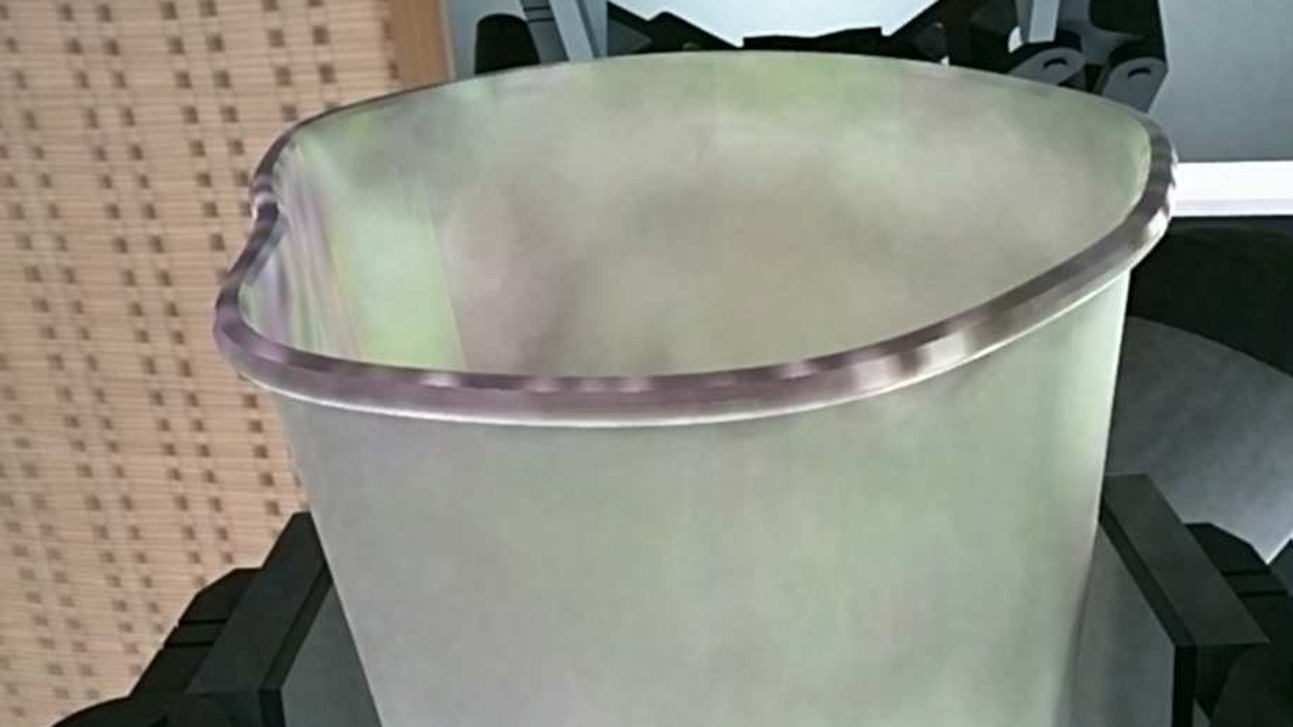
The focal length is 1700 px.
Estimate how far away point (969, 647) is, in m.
0.12
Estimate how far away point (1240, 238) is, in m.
0.52
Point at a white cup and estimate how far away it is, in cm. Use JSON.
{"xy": [701, 350], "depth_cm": 16.9}
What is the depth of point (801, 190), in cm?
16.1
